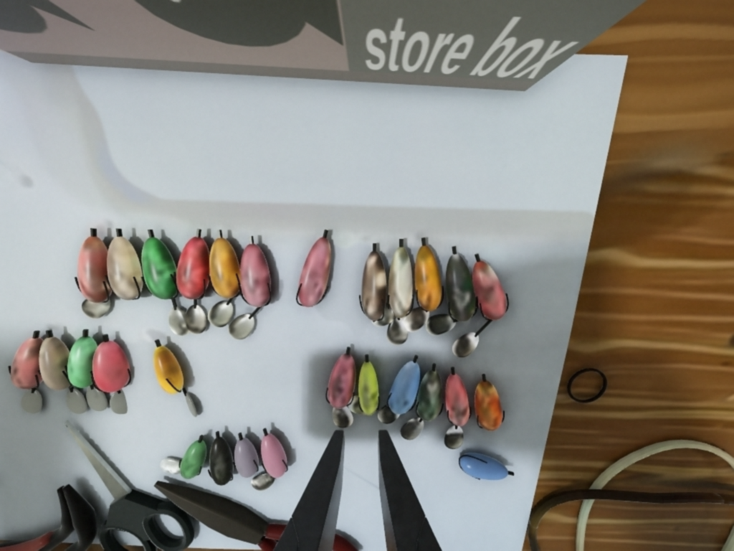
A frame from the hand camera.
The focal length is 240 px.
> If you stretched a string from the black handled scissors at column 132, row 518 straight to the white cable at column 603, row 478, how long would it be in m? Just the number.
0.321
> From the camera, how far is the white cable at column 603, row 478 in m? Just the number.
0.160
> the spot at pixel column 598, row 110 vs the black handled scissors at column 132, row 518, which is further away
black handled scissors at column 132, row 518
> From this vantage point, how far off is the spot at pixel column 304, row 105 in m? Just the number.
0.116
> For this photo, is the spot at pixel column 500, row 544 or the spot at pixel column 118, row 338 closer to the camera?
spot at pixel column 118, row 338
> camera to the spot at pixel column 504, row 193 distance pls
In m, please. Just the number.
0.124
